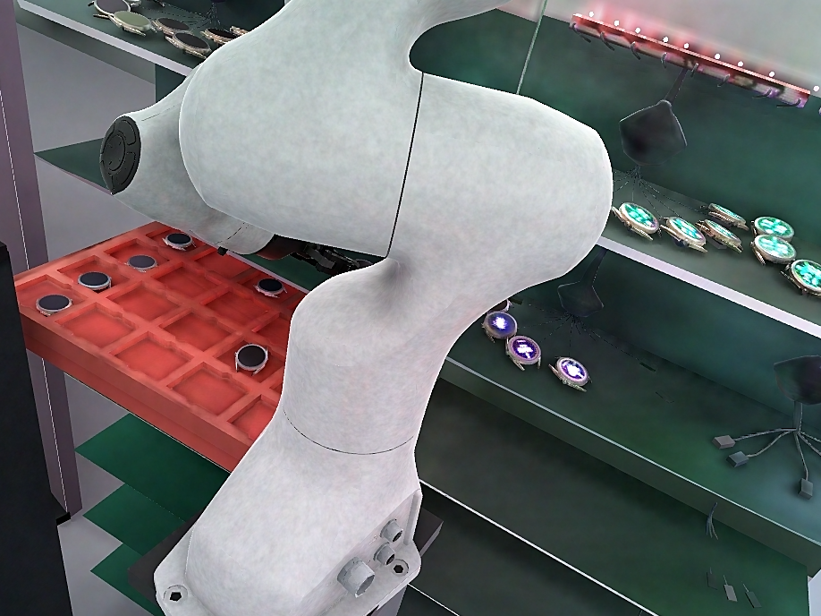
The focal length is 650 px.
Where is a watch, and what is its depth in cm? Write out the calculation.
Pixel: (776, 249)
Opposite edges: (753, 250), (793, 247)
Size in the image = √((793 - 753)² + (250 - 247)²) = 40 px
Physical size ≈ 4.7 cm
Distance from the camera = focal length × physical size / size in the image = 650 × 4.7 / 40 = 76.4 cm
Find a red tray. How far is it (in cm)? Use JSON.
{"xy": [229, 461], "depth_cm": 89.4}
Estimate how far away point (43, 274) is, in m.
1.035
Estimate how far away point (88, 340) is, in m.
0.955
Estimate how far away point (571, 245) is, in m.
0.374
